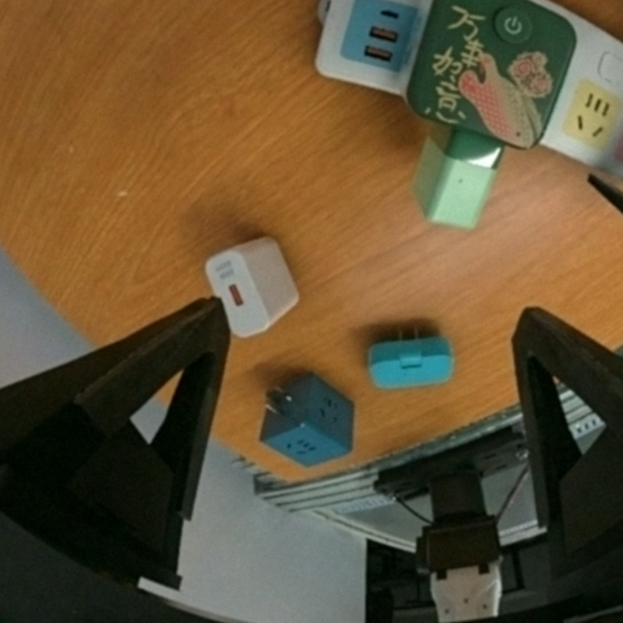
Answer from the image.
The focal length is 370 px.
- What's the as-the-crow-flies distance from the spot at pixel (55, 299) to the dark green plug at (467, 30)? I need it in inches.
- 16.7in.
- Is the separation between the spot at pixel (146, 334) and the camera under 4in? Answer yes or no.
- Yes.
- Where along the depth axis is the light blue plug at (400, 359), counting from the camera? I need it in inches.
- 10.3in.
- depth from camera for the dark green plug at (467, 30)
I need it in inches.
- 3.4in.
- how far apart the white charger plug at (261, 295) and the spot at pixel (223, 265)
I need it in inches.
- 1.1in.
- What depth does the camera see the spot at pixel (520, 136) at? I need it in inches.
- 4.2in.
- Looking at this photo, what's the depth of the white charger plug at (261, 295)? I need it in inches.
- 8.3in.
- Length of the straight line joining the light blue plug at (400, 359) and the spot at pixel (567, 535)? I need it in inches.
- 8.0in.
